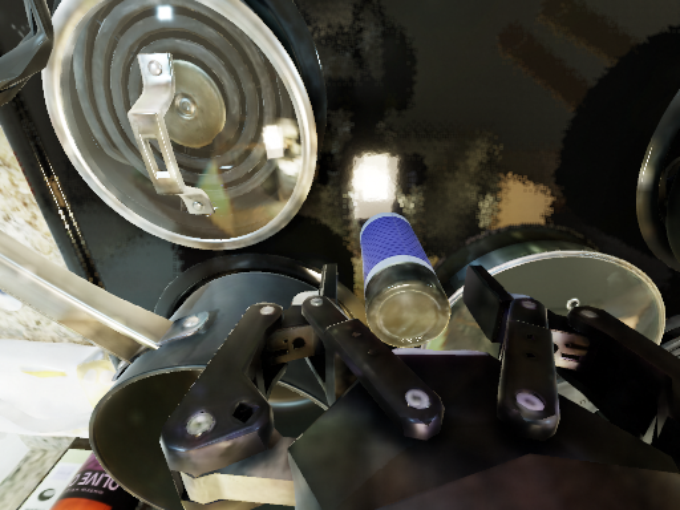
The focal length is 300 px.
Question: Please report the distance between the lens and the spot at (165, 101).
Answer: I'd estimate 170 mm.

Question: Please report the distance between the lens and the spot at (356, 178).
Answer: I'd estimate 236 mm.

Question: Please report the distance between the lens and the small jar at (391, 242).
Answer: I'd estimate 192 mm.

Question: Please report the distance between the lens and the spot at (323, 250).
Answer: I'd estimate 264 mm.

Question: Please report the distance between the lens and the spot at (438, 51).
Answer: I'd estimate 197 mm.

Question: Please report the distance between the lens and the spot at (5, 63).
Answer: I'd estimate 82 mm.

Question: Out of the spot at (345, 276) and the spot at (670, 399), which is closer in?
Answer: the spot at (670, 399)

